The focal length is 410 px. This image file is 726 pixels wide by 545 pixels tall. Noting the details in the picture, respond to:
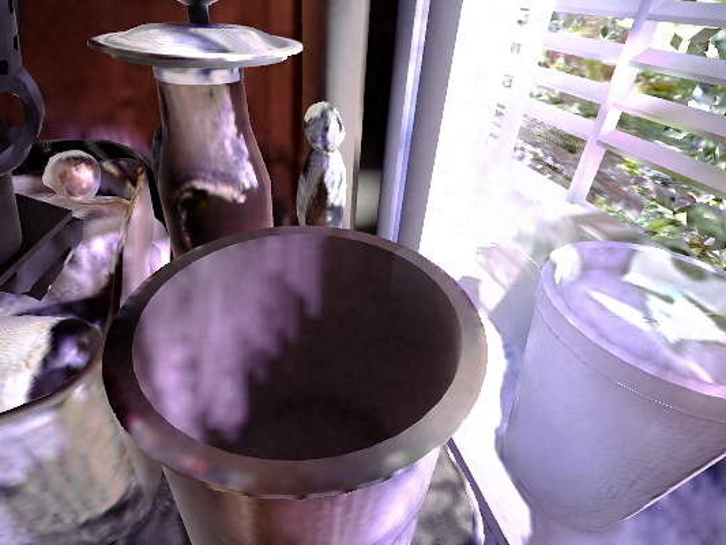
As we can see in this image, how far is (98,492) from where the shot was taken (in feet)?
0.777

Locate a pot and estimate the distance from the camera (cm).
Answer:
(200,371), 27.9 cm

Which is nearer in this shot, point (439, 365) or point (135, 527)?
point (439, 365)

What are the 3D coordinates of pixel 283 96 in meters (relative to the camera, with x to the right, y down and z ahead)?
(-0.109, -0.241, 0.556)

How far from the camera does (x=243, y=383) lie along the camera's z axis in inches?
12.92

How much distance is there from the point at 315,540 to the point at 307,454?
164 millimetres

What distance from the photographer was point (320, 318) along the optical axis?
32.0 cm

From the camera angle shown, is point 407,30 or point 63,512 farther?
point 407,30

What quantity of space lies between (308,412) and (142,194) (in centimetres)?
25.0

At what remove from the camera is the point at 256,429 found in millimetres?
350

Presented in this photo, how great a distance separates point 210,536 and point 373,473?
0.349 feet

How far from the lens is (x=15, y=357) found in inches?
10.18

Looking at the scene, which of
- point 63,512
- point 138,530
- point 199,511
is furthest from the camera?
point 138,530

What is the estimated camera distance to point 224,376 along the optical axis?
0.306m

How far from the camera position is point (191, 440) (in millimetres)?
148

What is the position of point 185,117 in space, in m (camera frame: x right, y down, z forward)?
(-0.163, -0.142, 0.370)

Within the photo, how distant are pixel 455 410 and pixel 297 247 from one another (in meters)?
0.158

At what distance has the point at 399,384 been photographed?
0.312 meters

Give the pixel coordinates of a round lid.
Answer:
[198, 37]
